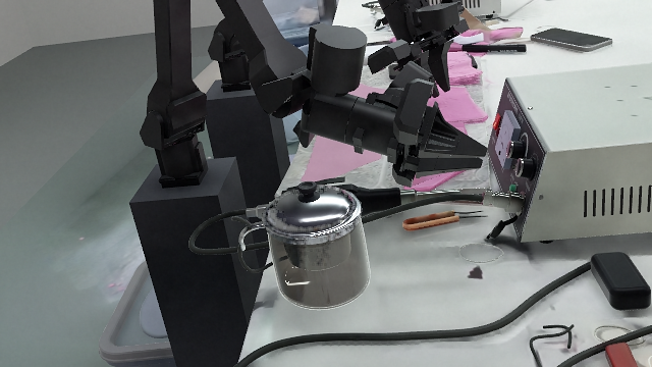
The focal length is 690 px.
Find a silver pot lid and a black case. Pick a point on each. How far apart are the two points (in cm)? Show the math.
Silver pot lid: at (323, 205), depth ≈ 71.6 cm
Black case: at (631, 282), depth ≈ 67.1 cm
Offset in the image plane ≈ 30.6 cm
Depth offset = 71.6 − 67.1 = 4.5 cm
Straight-line distance = √(offset in the image plane² + depth offset²) = √(30.6² + 4.5²) = 30.9 cm
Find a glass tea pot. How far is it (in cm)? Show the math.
Location: (326, 279)
Edges: (275, 272), (368, 258)
Apparent size = √((368 − 275)² + (272 − 258)²) = 94 px
Real size ≈ 10.2 cm
Distance from the camera = focal length × real size / apparent size = 690 × 10.2 / 94 = 74.9 cm
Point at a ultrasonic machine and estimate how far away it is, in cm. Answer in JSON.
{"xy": [584, 147], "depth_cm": 72.9}
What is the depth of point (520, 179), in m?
0.814
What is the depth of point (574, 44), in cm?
143.0
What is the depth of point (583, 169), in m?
0.737
